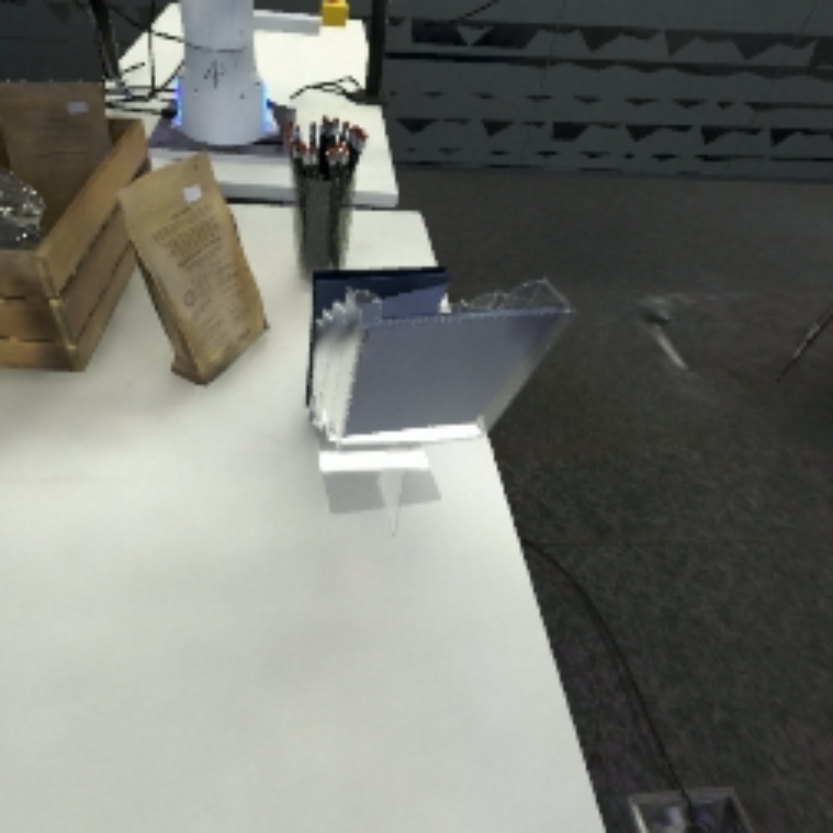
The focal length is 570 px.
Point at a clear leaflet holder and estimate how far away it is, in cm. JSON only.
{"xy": [363, 465], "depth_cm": 54.0}
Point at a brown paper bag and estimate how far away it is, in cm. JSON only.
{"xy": [225, 304], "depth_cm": 60.0}
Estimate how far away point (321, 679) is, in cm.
40.3
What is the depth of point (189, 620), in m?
0.43
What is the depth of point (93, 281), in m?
0.62
